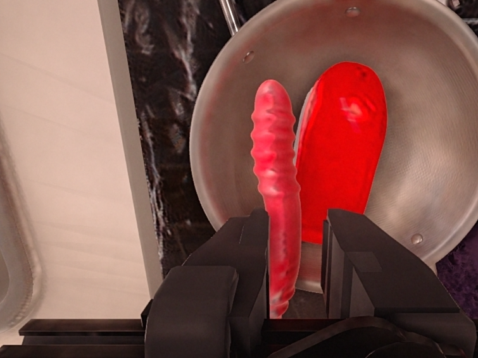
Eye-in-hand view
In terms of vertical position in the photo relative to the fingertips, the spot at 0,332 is further down.
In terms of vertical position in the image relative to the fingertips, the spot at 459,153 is further up.
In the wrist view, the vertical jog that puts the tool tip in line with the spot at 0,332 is 7.1 centimeters down.
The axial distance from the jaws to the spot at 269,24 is 1.5 centimeters.
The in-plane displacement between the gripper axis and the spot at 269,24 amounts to 0.8 centimeters to the left and 6.0 centimeters up.
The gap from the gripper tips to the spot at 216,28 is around 8.4 centimeters.
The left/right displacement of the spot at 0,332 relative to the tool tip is 14.3 centimeters to the left.
